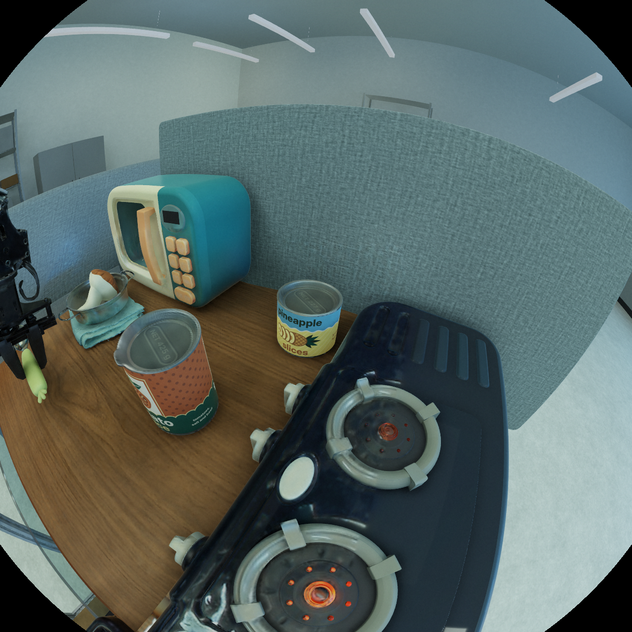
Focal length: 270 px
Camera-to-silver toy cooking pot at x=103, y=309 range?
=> Judging by eye, the silver toy cooking pot at x=103, y=309 is 10.4 in from the camera.
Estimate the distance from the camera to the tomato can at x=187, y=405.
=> The depth of the tomato can at x=187, y=405 is 6.8 in.
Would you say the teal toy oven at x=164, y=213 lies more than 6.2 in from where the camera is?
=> yep
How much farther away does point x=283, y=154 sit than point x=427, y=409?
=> From the viewpoint, point x=283, y=154 is farther than point x=427, y=409 by approximately 4.3 in.
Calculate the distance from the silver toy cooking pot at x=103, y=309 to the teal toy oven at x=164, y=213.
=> Measured point to point, the silver toy cooking pot at x=103, y=309 and the teal toy oven at x=164, y=213 are 5.7 in apart.
